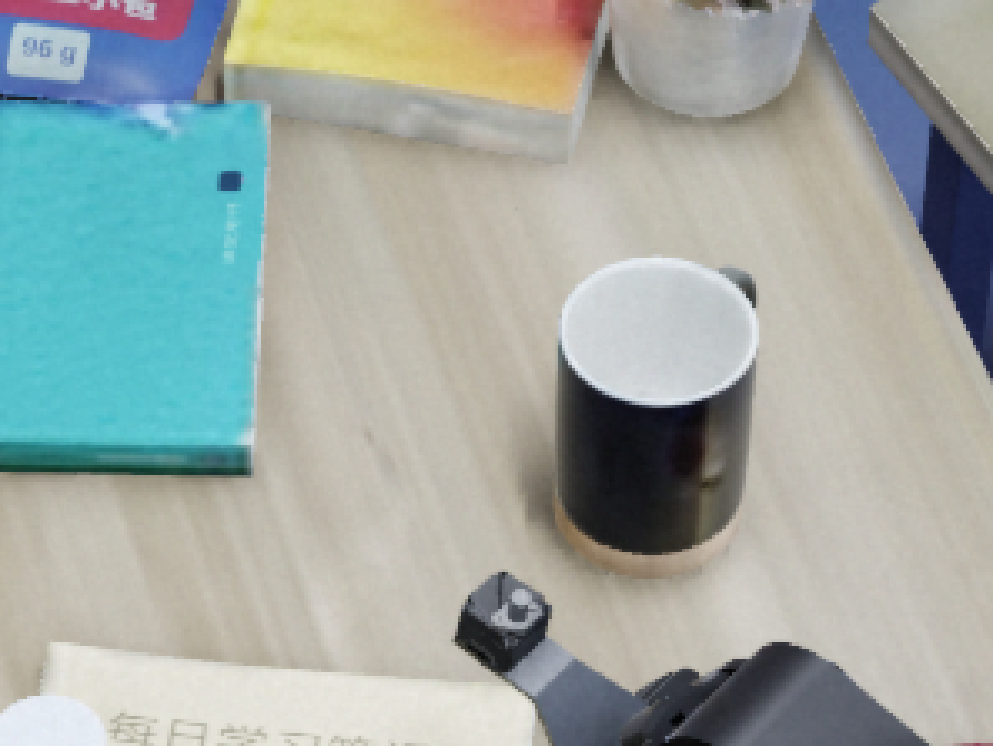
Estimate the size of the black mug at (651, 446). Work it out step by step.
Real size ≈ 12.8 cm
Opposite edges: (644, 578), (663, 257)
Apparent size = sqrt((663 - 644)^2 + (578 - 257)^2) = 322 px
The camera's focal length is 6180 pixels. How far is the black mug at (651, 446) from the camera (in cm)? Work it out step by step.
Depth = focal length * real size / apparent size = 6180 * 12.8 / 322 = 245.7 cm
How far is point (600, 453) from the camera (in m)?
2.41
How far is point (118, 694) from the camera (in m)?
2.40
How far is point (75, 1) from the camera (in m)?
2.62
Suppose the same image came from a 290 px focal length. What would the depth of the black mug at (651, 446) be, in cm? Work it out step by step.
Depth = focal length * real size / apparent size = 290 * 12.8 / 322 = 11.5 cm
